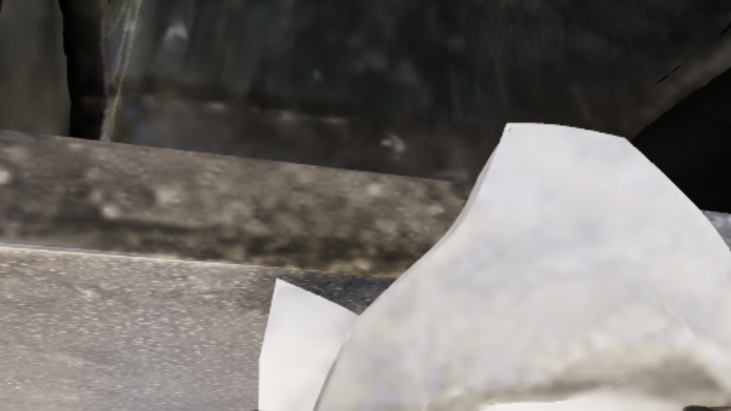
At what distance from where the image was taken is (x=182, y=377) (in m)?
0.39

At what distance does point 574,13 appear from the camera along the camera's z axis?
0.62 metres

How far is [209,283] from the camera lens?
23.8cm

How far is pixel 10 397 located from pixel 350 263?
0.29 m

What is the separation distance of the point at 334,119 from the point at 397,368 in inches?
26.01

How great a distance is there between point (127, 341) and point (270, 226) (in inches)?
4.53

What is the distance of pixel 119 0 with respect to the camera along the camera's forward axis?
0.46m

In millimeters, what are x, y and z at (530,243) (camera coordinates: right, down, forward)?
(20, 5, 96)

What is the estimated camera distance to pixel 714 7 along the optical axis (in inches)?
19.18

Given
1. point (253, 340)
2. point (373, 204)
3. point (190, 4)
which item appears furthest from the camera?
point (190, 4)

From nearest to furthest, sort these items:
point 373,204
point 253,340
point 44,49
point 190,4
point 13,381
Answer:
point 373,204 < point 253,340 < point 13,381 < point 44,49 < point 190,4

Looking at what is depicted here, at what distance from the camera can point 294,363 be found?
212mm

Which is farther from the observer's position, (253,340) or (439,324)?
(253,340)

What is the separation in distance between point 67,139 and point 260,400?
91 millimetres

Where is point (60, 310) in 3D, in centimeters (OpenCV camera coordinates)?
(-10.2, 3.5, 26.4)

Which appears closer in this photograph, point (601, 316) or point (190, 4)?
point (601, 316)

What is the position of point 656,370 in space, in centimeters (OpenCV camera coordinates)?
(4.1, 2.3, 11.2)

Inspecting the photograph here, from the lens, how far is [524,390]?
0.331ft

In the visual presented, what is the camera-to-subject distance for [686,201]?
111 millimetres

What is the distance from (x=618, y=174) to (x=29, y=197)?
0.533 ft

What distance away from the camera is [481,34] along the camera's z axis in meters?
0.76

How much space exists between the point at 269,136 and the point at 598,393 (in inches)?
24.05
